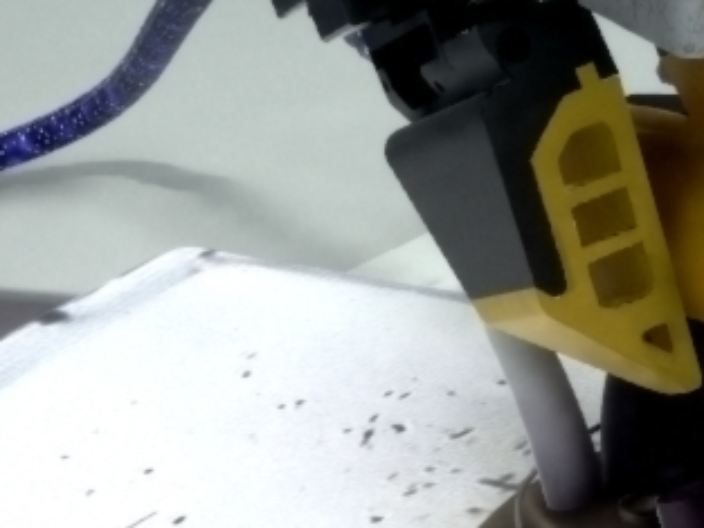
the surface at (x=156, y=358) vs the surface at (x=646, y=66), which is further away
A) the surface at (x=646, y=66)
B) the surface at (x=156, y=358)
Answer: A) the surface at (x=646, y=66)
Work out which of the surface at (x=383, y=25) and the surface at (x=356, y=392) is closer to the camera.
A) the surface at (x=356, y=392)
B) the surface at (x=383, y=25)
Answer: B) the surface at (x=383, y=25)
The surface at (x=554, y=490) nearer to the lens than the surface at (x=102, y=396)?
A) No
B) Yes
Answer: B) Yes
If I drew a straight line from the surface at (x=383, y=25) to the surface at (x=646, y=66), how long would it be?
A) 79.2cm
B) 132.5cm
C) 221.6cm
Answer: A) 79.2cm
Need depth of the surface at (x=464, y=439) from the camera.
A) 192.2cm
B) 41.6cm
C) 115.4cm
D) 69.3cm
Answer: D) 69.3cm
